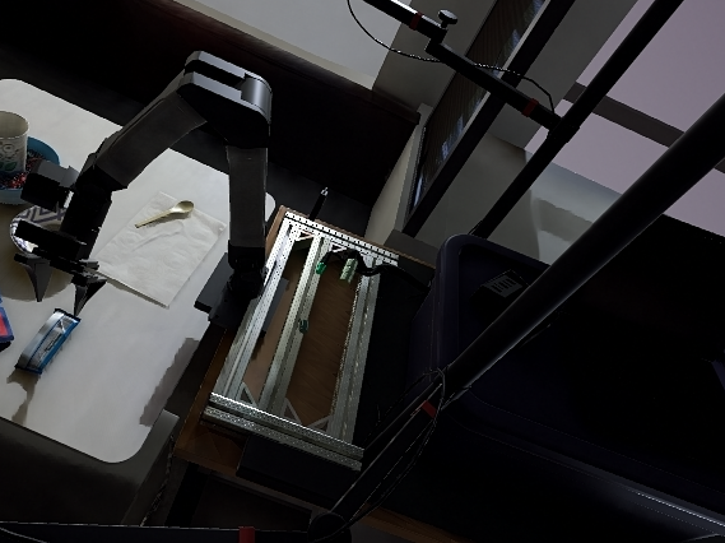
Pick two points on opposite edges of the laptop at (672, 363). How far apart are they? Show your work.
Real size ≈ 34.9 cm
Edge pixels: (647, 443), (713, 233)
Size in the image = √((713 − 647)² + (443 − 233)²) = 220 px
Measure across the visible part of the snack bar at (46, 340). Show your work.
Real size ≈ 11.9 cm
Edge pixels: (26, 370), (67, 313)
Size in the image = √((67 − 26)² + (370 − 313)²) = 70 px
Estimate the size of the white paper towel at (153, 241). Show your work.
Real size ≈ 18.1 cm
Edge pixels: (128, 223), (193, 271)
Size in the image = √((193 − 128)² + (271 − 223)²) = 81 px
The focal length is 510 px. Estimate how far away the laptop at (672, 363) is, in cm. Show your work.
Distance = focal length × real size ÷ size in the image = 510 × 34.9 ÷ 220 = 80.9 cm
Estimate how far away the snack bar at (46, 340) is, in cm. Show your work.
Distance = focal length × real size ÷ size in the image = 510 × 11.9 ÷ 70 = 86.7 cm
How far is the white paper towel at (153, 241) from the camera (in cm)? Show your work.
Distance = focal length × real size ÷ size in the image = 510 × 18.1 ÷ 81 = 114.0 cm
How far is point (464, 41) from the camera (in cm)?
161.4
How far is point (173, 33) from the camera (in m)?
1.658
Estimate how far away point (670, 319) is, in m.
0.870
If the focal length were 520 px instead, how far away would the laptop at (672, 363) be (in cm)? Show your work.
Distance = focal length × real size ÷ size in the image = 520 × 34.9 ÷ 220 = 82.5 cm
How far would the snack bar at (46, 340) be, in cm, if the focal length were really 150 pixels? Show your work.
Distance = focal length × real size ÷ size in the image = 150 × 11.9 ÷ 70 = 25.5 cm
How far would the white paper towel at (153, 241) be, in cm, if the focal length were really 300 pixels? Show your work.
Distance = focal length × real size ÷ size in the image = 300 × 18.1 ÷ 81 = 67.0 cm
